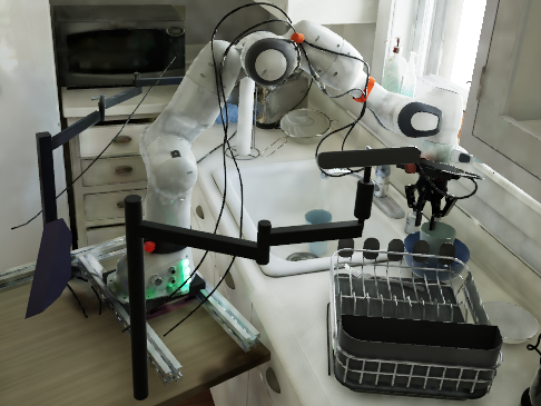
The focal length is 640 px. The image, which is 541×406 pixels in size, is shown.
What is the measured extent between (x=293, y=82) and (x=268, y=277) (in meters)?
1.08

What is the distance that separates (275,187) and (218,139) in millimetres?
344

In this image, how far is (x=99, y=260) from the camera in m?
1.78

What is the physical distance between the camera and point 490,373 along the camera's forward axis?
124.2 centimetres

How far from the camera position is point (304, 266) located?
165.5cm

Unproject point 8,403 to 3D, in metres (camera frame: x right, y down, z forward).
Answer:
(-0.535, 0.407, 1.334)

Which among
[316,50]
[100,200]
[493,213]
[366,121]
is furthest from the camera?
[100,200]

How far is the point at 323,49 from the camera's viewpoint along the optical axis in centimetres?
139.0

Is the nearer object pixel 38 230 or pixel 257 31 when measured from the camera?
pixel 257 31

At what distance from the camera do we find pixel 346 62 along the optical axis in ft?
4.67

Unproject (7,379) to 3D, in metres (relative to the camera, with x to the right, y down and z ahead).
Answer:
(-0.560, 0.375, 1.389)

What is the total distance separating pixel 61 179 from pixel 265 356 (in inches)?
55.00

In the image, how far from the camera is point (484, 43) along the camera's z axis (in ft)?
3.69

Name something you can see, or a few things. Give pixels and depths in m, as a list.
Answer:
- window sash [425, 13]: 2.018 m
- paper towel roll [243, 136]: 2.222 m
- dish rack [444, 251]: 1.559 m
- cutlery caddy [371, 335]: 1.283 m

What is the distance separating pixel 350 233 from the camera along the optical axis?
1142mm

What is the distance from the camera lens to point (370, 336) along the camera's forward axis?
1.28 m

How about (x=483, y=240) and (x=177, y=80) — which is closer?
(x=483, y=240)

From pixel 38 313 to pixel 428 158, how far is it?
1.00 meters
